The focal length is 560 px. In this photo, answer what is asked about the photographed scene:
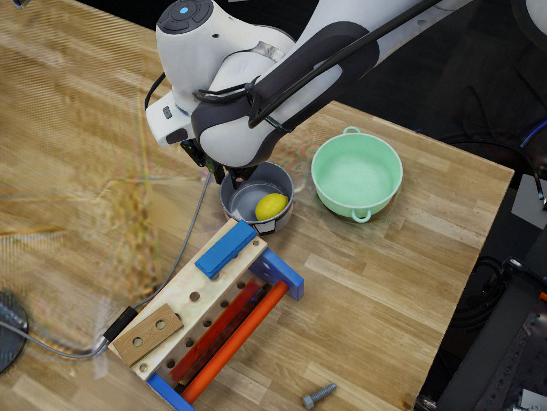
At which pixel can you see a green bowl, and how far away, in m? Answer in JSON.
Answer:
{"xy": [343, 186], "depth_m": 0.991}

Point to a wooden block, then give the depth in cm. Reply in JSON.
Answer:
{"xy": [124, 347], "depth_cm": 73.1}

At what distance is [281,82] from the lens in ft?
1.77

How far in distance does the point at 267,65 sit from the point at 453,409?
0.53m

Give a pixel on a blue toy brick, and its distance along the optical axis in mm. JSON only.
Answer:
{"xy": [229, 240], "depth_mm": 798}

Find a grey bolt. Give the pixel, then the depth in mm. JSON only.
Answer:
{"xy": [313, 398], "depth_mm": 797}

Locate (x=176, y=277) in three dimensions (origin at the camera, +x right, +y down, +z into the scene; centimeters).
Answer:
(-13.7, 10.1, 78.7)

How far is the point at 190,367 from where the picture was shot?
0.83m

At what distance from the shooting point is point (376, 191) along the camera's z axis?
98.3 centimetres

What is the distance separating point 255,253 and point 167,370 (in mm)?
222

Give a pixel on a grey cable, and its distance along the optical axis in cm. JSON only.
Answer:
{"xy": [117, 326], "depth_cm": 86.4}

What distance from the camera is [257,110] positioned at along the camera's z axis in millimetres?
533

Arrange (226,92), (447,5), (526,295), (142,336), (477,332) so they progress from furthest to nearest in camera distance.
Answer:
(477,332) > (526,295) > (142,336) > (226,92) > (447,5)

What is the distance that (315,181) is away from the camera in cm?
93.8

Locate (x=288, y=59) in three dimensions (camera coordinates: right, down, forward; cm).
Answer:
(1.4, -13.9, 52.9)

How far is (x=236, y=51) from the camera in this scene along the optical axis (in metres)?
0.65

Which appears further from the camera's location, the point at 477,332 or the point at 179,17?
the point at 477,332

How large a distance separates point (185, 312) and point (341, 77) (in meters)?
0.40

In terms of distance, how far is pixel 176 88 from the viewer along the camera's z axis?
2.315 feet

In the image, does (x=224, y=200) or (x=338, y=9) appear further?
(x=224, y=200)

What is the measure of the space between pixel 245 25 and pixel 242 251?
12.36 inches

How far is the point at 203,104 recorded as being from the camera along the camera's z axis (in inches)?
24.13
